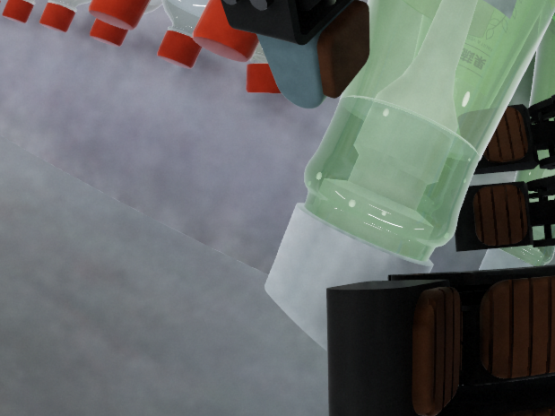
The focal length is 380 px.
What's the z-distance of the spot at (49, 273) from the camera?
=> 13.8 centimetres
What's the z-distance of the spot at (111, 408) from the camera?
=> 8.8 centimetres
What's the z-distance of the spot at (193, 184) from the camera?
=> 31.2 centimetres
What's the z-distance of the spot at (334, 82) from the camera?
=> 7.9 centimetres
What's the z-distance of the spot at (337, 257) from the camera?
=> 8.7 centimetres
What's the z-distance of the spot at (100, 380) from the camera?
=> 9.6 centimetres
